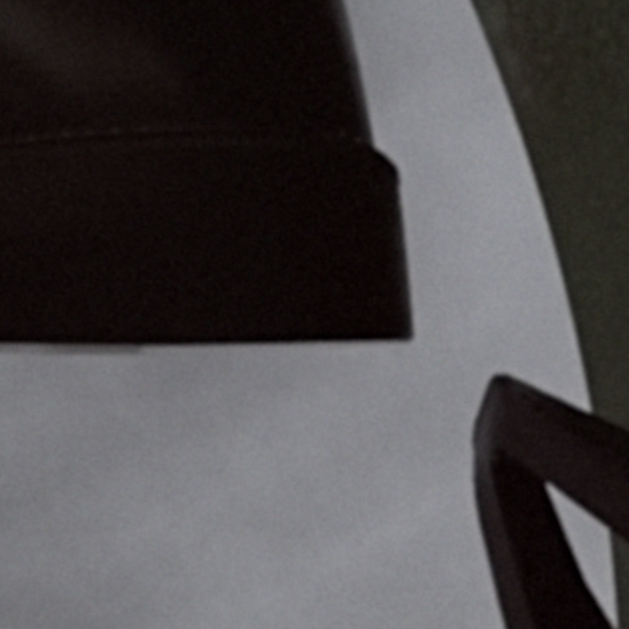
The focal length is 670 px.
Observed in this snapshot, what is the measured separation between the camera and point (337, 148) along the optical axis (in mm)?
90

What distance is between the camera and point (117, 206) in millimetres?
78

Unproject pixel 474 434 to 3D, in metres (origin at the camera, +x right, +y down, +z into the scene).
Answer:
(0.028, 0.021, 0.112)

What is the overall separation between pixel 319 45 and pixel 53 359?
13.1 cm

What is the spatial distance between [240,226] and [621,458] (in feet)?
0.182

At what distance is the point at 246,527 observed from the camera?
22.5cm

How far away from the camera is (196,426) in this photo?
20.6 centimetres

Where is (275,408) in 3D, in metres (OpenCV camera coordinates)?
(-0.012, 0.030, 0.211)

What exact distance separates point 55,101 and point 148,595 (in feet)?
0.650

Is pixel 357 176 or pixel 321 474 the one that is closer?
pixel 357 176

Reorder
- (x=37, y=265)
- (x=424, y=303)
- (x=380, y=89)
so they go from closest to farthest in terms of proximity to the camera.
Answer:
1. (x=37, y=265)
2. (x=380, y=89)
3. (x=424, y=303)

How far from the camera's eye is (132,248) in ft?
0.256

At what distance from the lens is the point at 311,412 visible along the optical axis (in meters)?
0.216

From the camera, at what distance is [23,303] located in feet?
0.249

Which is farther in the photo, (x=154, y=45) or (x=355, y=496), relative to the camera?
(x=355, y=496)

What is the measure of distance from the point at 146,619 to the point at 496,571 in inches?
6.89

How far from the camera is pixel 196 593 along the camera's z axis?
23.0 centimetres

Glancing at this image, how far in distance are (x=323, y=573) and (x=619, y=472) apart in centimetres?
18.9

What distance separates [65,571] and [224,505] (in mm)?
62

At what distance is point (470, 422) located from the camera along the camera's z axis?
0.237m

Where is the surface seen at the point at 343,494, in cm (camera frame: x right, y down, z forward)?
(1.2, 6.4, 23.1)

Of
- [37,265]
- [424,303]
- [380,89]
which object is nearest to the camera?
[37,265]
